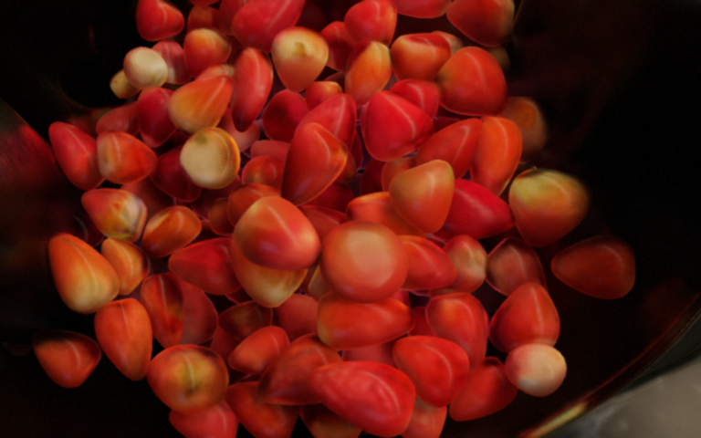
> Could you figure out which of the spot at (508,12) and the red strawberry at (365,265) is farther away?
The spot at (508,12).
> Okay, the spot at (653,313) versus the spot at (348,64): which one's closer to the camera?
The spot at (653,313).
> The spot at (180,397) further away than the spot at (625,179)? (Y/N)
N.
> how far is it the spot at (508,12) to the red strawberry at (365,265)
Roughly is fine.
Roughly 14 centimetres.
> Compute the norm of the vector from the spot at (625,179) to the spot at (180,397). Roughly is fine.
Roughly 21 centimetres.
> The spot at (323,318) is how far from the camera? Roughly is fine.
Roughly 19 centimetres.
